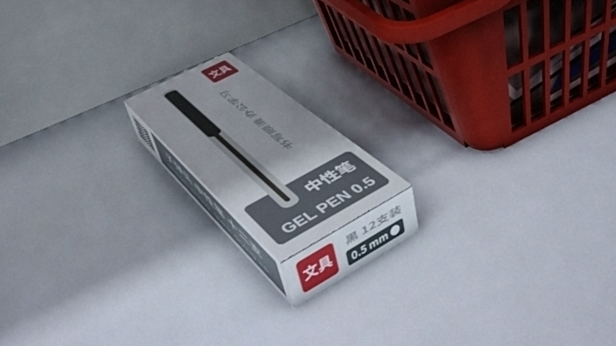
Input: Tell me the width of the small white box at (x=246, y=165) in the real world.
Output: 59 mm
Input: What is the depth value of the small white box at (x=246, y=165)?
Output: 316 mm
